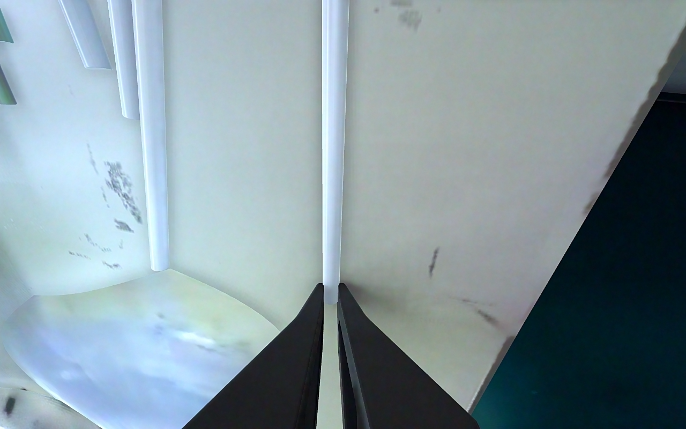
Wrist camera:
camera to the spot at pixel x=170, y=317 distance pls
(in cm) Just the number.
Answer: 13.1
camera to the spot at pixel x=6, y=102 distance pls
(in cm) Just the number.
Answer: 9.9
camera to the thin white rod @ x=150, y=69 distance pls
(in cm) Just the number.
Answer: 8.2
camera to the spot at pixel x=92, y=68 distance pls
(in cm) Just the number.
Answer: 8.6
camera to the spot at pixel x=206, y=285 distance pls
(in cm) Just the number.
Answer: 12.3
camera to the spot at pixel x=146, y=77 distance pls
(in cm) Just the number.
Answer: 8.2
